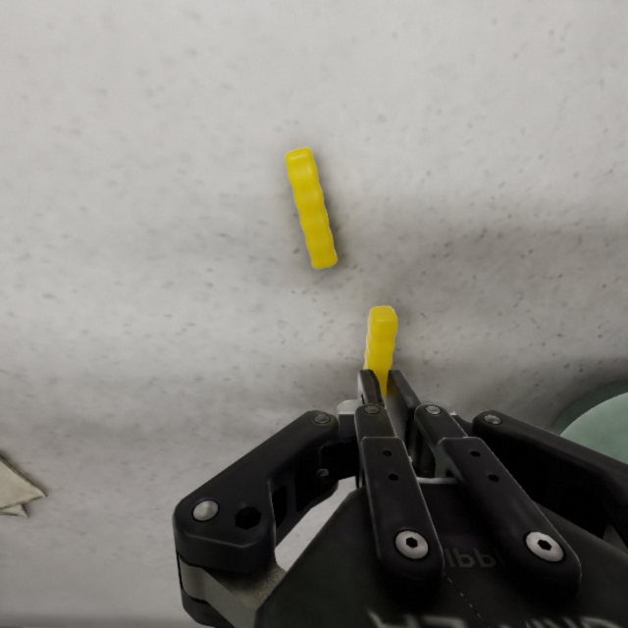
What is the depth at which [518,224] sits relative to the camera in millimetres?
159

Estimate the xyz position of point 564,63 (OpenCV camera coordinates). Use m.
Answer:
(0.093, -0.093, 0.130)

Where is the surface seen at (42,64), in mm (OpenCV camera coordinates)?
(-99, -91, 128)

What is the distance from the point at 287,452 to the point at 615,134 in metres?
0.177

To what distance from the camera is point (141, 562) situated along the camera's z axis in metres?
0.294

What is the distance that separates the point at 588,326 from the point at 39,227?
275 mm

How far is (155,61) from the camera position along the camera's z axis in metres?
0.128

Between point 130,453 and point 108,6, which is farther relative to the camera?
point 130,453

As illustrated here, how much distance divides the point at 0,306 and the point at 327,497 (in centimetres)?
18.4

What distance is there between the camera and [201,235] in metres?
0.160

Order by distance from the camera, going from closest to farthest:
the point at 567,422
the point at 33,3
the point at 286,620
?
the point at 286,620 → the point at 33,3 → the point at 567,422

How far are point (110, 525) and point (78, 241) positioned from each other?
0.228m

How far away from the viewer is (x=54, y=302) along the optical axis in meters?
0.175

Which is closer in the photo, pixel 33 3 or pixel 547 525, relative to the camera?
pixel 547 525

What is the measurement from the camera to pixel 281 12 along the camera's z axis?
12.2 centimetres

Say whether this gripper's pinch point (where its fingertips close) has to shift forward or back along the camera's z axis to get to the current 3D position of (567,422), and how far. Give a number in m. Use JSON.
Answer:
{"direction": "forward", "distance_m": 0.044}

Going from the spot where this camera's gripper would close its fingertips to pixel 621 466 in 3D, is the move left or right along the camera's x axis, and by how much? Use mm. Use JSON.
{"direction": "right", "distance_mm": 51}

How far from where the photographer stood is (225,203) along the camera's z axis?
6.02 inches

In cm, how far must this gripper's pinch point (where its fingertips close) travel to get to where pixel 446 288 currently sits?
6.0

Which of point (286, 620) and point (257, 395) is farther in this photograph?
point (257, 395)

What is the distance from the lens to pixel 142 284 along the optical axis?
0.561 ft

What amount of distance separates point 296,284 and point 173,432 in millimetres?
129

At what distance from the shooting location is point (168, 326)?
0.600ft

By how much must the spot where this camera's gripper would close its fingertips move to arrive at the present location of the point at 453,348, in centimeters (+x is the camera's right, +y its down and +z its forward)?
(4.6, -1.6, 2.4)

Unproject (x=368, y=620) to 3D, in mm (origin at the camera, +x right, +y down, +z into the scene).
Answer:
(9, 52, 60)

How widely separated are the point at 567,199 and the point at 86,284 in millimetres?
226

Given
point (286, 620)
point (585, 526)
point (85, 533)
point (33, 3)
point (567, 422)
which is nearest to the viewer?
point (286, 620)
